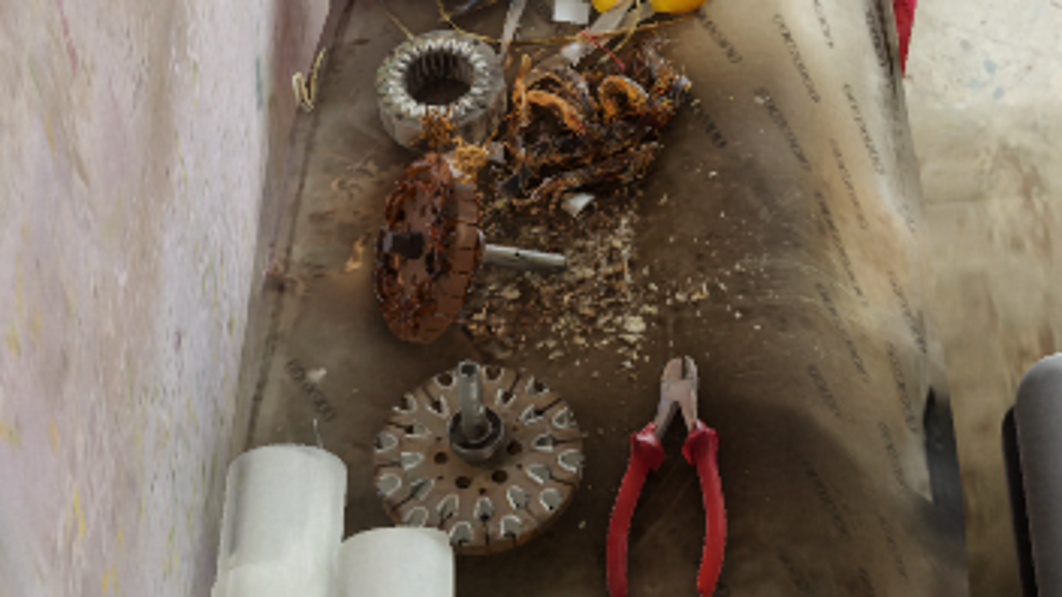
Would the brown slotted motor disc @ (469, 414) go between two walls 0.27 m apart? yep
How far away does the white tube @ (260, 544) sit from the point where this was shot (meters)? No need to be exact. 1.8 m
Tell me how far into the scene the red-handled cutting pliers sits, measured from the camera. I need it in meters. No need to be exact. 1.9 m
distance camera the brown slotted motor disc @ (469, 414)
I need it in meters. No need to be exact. 1.9 m
